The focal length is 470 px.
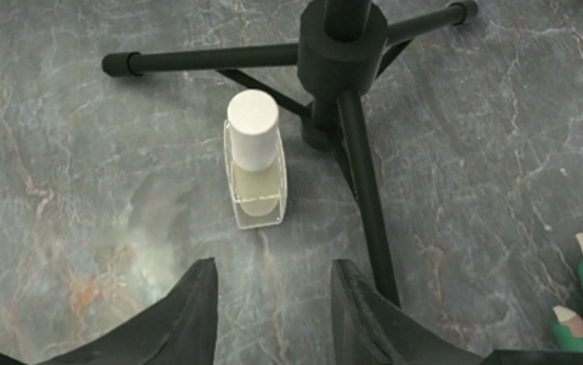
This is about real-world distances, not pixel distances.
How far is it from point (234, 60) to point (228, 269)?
0.266 feet

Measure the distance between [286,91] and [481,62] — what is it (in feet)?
0.327

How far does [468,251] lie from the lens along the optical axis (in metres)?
0.194

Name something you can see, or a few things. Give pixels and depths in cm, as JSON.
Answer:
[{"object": "nail polish bottle", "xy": [267, 209], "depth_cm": 17.5}, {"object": "black tripod stand", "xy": [353, 53], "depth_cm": 14.2}, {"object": "white nail polish cap", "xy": [253, 108], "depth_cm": 14.3}]

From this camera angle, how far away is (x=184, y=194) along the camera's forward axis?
7.89 inches

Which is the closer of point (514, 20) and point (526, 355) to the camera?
point (526, 355)

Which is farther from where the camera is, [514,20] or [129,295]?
[514,20]

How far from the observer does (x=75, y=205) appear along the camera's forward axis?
0.646ft

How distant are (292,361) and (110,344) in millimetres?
107

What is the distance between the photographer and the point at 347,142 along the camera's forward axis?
158mm

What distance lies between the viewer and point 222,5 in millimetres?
244

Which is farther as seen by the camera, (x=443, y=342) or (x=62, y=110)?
(x=62, y=110)

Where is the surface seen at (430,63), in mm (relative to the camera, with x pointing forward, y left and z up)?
(233, -69, 59)

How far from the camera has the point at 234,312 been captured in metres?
0.181

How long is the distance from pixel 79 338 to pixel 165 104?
0.344 feet

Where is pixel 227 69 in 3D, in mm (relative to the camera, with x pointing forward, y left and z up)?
(188, 25, 44)

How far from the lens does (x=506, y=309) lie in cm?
18.4

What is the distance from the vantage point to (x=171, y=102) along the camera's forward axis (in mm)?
219
